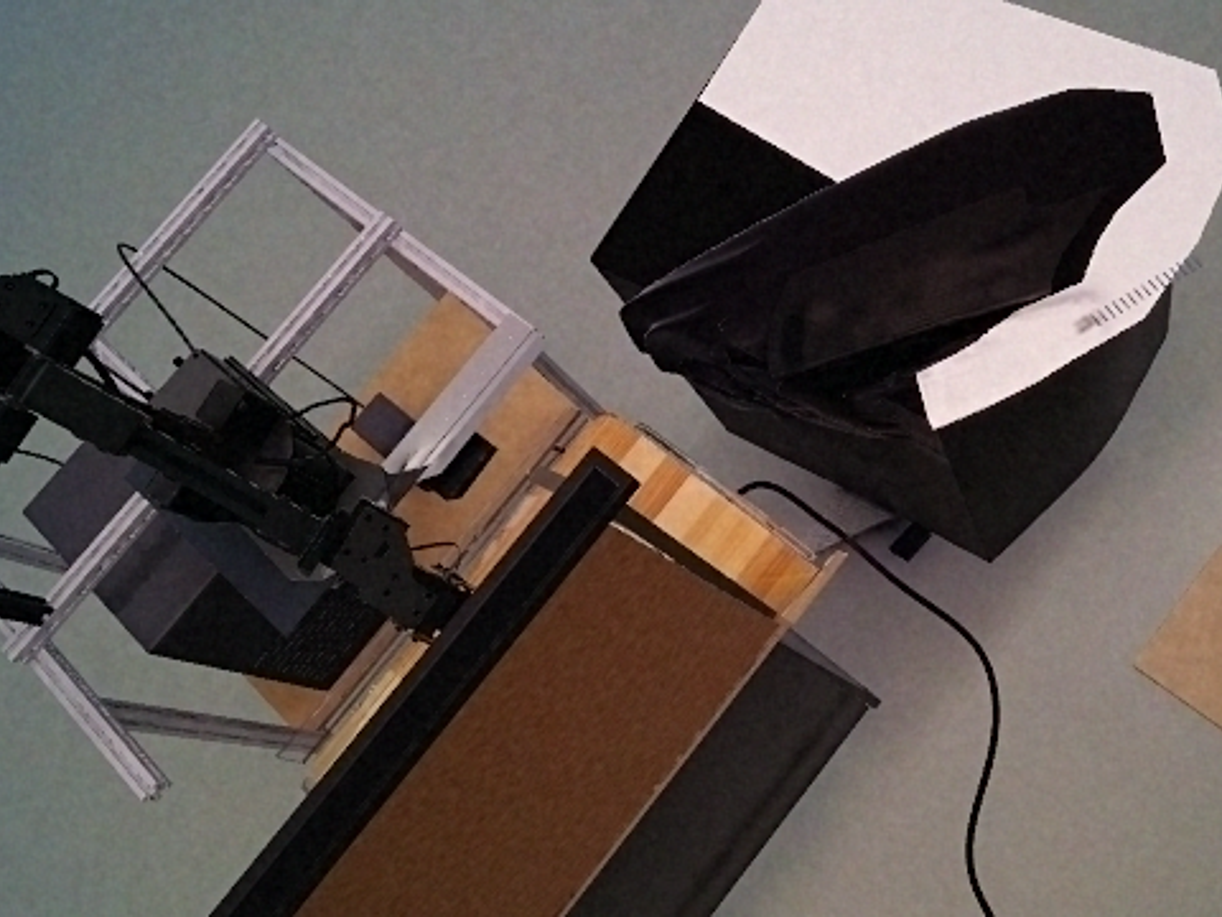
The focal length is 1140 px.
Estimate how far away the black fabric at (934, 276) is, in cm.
109.6
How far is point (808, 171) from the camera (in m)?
1.093
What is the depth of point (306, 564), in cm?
68.6
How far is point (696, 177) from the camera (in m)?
1.121
